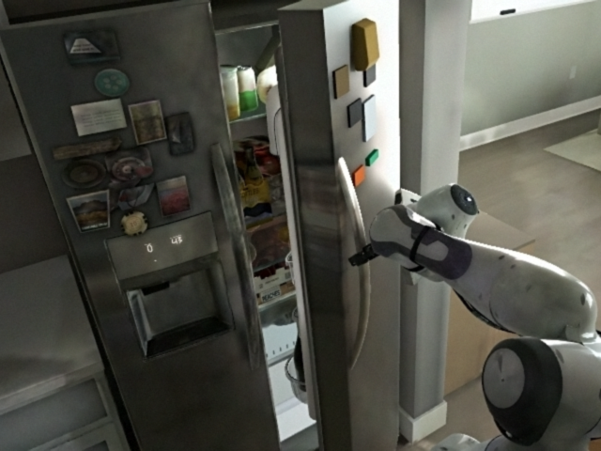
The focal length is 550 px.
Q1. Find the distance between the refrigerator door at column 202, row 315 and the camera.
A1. about 1.54 m

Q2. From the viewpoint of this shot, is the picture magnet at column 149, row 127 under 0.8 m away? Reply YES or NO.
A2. NO

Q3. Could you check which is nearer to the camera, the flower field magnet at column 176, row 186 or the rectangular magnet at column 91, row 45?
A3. the rectangular magnet

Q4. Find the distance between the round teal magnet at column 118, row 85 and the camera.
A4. about 1.12 m

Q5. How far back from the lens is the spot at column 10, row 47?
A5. about 1.04 m

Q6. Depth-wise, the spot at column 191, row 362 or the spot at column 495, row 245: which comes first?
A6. the spot at column 191, row 362

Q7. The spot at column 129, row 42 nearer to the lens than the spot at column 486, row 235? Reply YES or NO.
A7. YES

